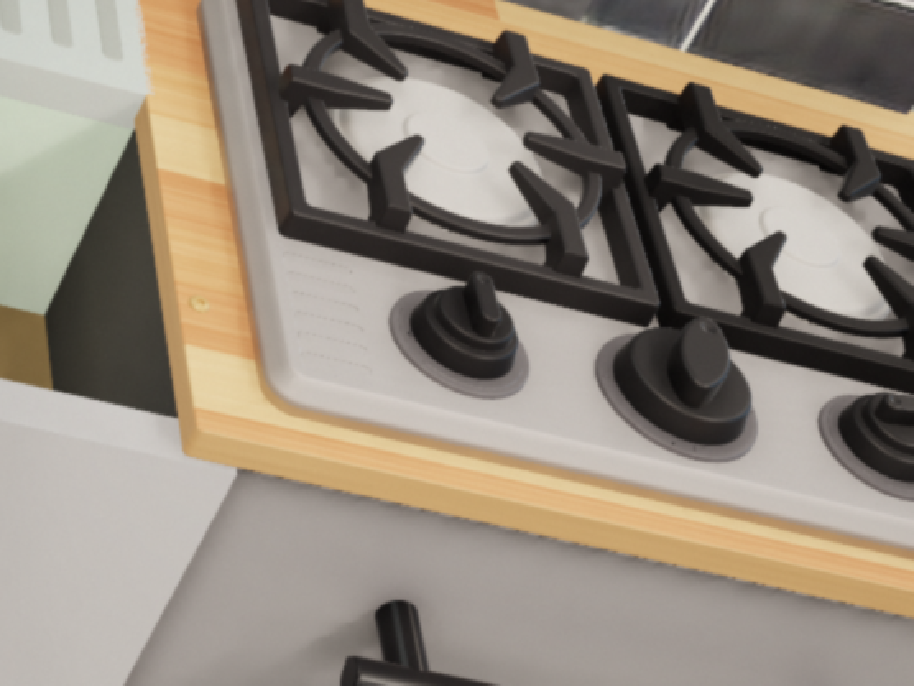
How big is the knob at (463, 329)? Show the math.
Real size: about 3.3 cm
Edges: (443, 289), (489, 379)
Apparent size = sqrt((489 - 443)^2 + (379 - 289)^2) = 101 px
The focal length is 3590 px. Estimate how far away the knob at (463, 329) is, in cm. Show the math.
Depth = focal length * real size / apparent size = 3590 * 3.3 / 101 = 117.3 cm
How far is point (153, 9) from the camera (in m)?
1.257
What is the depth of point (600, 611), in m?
1.175
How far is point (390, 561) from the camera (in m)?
1.146
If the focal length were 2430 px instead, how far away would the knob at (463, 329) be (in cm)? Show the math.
Depth = focal length * real size / apparent size = 2430 * 3.3 / 101 = 79.4 cm
